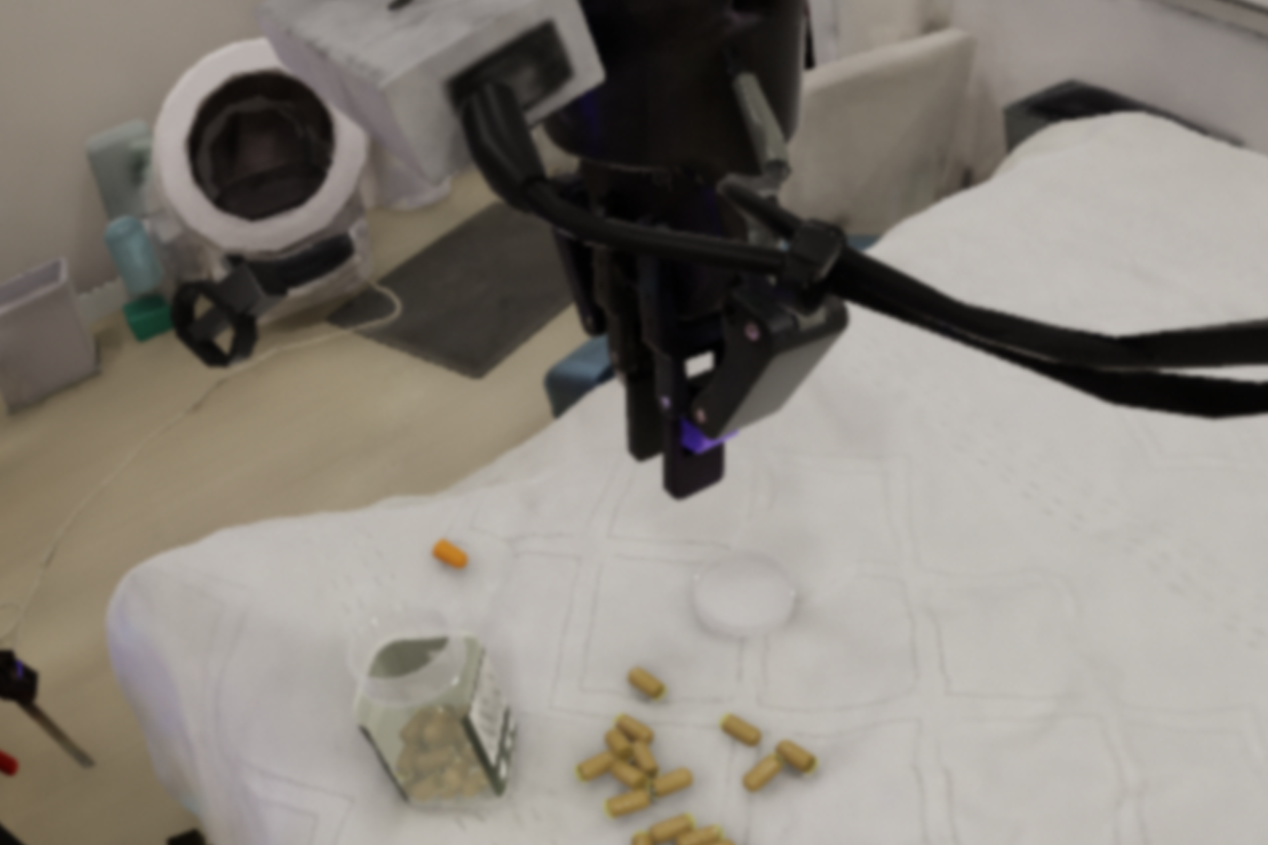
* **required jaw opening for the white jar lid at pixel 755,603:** 6.6 cm
